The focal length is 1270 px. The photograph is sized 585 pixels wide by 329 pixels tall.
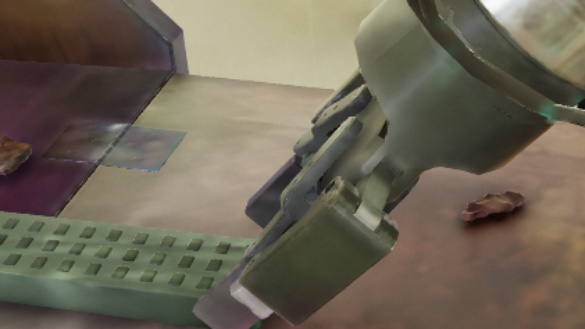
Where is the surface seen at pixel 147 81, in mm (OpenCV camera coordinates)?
(-85, -49, 745)

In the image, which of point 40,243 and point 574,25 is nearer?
point 574,25

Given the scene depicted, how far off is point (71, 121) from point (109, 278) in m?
0.185

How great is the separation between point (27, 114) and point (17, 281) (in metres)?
0.189

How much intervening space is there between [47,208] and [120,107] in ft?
0.347

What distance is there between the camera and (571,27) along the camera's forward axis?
1.317ft

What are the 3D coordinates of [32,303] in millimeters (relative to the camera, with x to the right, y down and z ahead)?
(-116, 62, 560)

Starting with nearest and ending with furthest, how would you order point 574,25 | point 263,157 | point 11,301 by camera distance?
point 574,25 → point 11,301 → point 263,157

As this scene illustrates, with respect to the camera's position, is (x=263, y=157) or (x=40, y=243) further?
(x=263, y=157)

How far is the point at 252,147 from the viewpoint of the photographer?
67.3 cm

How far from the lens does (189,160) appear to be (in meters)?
0.665

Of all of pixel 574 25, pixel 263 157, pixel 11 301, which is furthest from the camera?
pixel 263 157

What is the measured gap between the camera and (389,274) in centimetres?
57.4

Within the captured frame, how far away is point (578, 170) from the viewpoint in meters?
0.640

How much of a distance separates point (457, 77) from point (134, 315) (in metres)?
0.197

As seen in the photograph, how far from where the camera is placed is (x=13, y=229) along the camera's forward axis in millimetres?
582

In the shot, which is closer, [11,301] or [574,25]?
[574,25]

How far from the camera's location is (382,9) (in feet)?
1.487

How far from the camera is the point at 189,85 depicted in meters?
0.737

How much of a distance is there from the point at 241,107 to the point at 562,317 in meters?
0.241

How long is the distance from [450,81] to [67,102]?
13.91 inches

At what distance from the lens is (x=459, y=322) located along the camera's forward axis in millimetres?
542

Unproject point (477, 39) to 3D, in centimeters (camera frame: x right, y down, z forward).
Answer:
(6.0, -4.1, 42.0)
